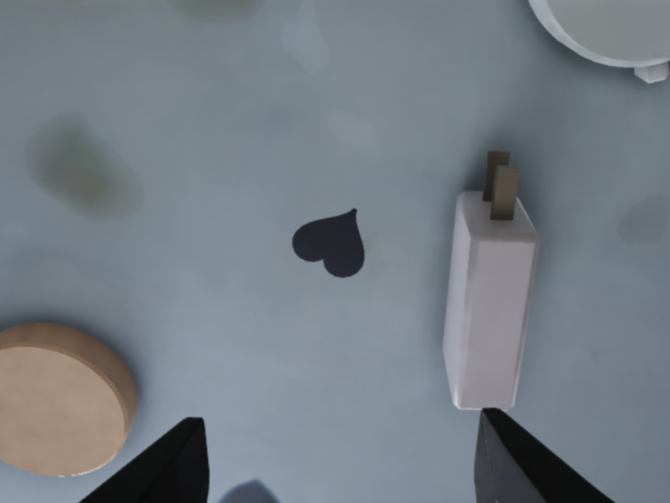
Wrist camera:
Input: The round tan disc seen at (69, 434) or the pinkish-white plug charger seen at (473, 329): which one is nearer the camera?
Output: pinkish-white plug charger
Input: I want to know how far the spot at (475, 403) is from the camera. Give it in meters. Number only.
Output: 0.200
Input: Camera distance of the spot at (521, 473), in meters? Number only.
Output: 0.084
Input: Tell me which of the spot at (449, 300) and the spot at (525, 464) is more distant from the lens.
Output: spot at (449, 300)
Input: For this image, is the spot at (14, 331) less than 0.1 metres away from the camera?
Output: no
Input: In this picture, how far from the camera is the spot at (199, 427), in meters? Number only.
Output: 0.107
